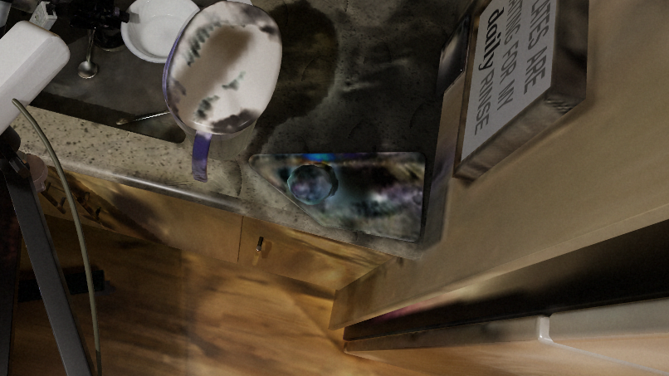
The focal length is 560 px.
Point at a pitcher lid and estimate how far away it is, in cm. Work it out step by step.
Pixel: (232, 86)
Endpoints: (175, 48), (277, 81)
Apparent span = sqrt((277 - 175)^2 + (81 - 48)^2) = 107 px
Physical span ≈ 15.0 cm
Distance = focal length * physical span / apparent span = 560 * 15.0 / 107 = 78.5 cm
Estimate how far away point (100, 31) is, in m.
1.277
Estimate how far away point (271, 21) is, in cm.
81.2
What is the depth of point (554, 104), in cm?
57.6
